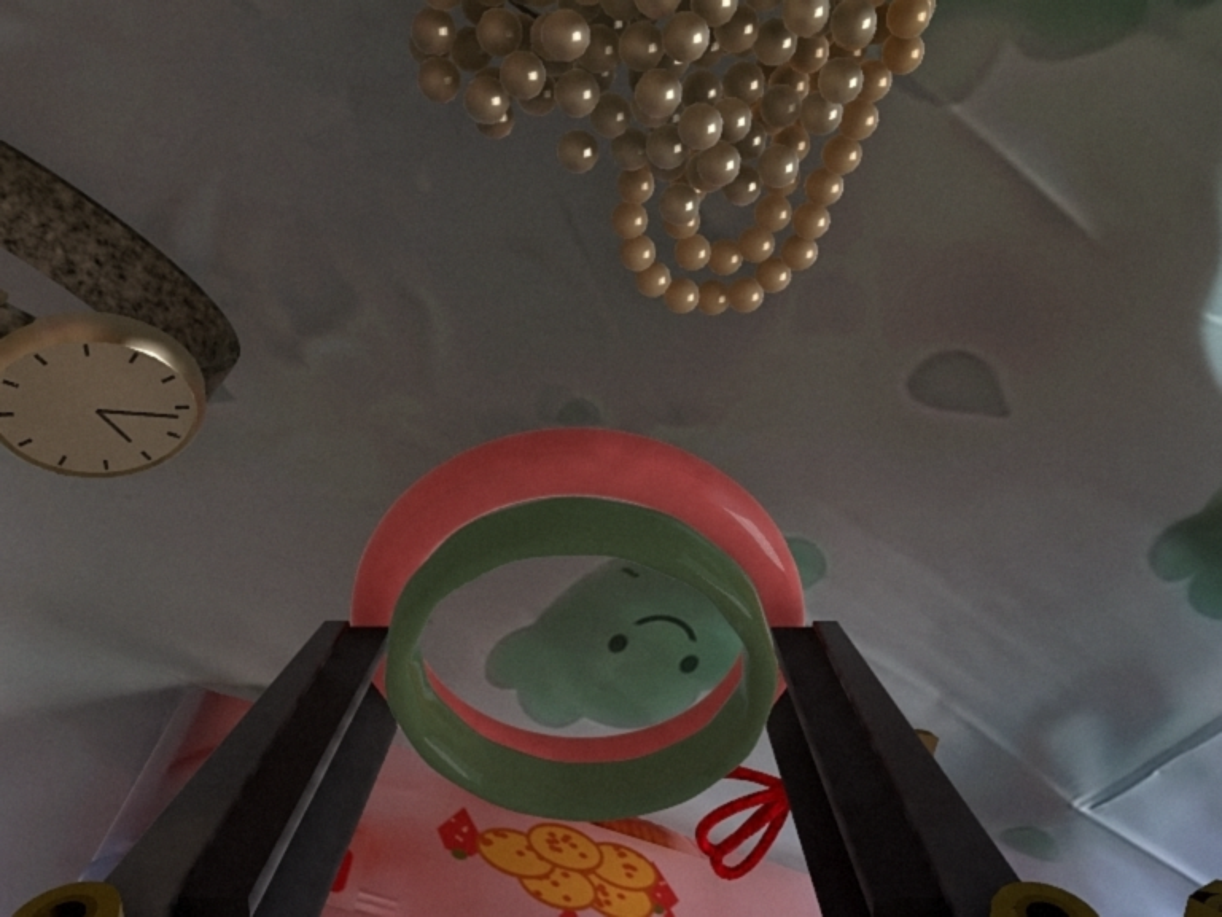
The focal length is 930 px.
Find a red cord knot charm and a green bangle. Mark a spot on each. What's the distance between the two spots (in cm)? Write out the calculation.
Red cord knot charm: pixel (778, 807), depth ≈ 19.6 cm
Green bangle: pixel (428, 715), depth ≈ 17.1 cm
Offset across the image ≈ 7.4 cm
Depth offset = 19.6 - 17.1 = 2.5 cm
Distance = sqrt(offset across the image^2 + depth offset^2) = sqrt(7.4^2 + 2.5^2) = 7.8 cm
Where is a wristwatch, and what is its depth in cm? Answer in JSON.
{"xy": [59, 368], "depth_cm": 11.8}
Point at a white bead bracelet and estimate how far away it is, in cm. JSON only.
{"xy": [699, 31], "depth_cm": 10.0}
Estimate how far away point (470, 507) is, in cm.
15.6
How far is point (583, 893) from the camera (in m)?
0.201
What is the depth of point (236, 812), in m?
0.113
